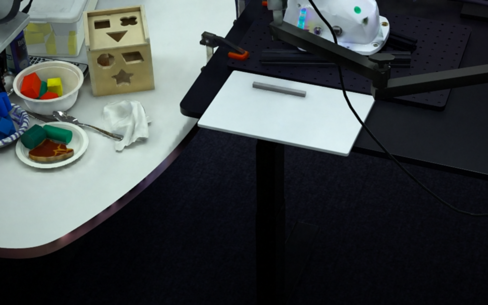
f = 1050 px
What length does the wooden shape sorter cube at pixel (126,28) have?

About 0.20 m.

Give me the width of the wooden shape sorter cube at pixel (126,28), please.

Probably around 0.14 m.

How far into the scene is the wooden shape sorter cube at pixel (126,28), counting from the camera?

Roughly 2.34 m.

